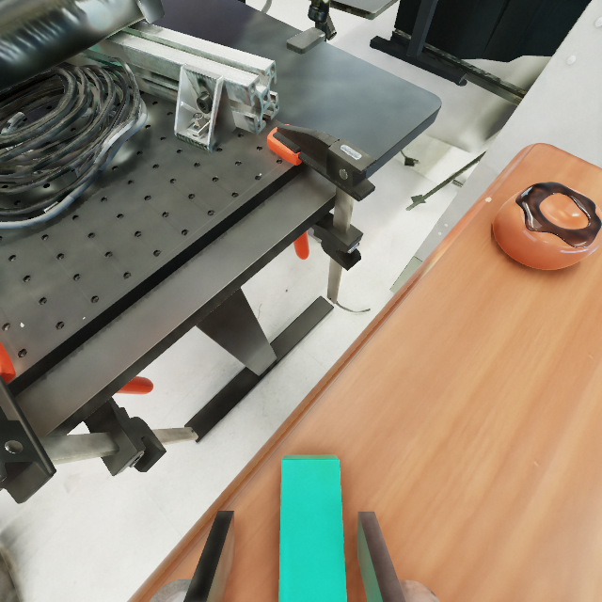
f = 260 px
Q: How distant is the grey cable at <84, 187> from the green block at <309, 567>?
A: 288 mm.
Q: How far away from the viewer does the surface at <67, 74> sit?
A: 219 mm.
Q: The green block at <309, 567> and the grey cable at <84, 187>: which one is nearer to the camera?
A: The green block.
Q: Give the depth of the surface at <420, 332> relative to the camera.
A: 167 mm.
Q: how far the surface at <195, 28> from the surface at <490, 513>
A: 562 mm.
